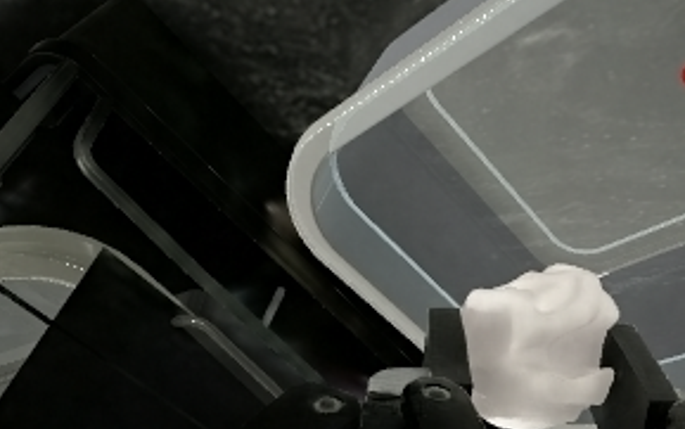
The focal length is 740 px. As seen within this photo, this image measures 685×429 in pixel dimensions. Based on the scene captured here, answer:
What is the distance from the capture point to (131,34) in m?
0.23

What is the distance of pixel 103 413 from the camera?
196 mm

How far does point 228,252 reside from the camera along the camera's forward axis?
29.5 cm

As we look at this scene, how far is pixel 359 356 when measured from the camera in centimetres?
31.9

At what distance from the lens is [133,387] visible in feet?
0.67

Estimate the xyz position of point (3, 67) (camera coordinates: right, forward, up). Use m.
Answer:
(-0.118, 0.283, 0.049)

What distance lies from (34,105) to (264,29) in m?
0.07

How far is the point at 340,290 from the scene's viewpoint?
25.9 centimetres

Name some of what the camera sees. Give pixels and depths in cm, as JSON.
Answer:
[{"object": "white crumpled scrap", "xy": [513, 349], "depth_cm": 14.8}]

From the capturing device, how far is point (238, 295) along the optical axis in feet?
1.03

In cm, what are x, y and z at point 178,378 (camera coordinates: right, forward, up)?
(-4.7, 21.6, -4.8)

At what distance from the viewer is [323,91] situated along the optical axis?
24.8 centimetres
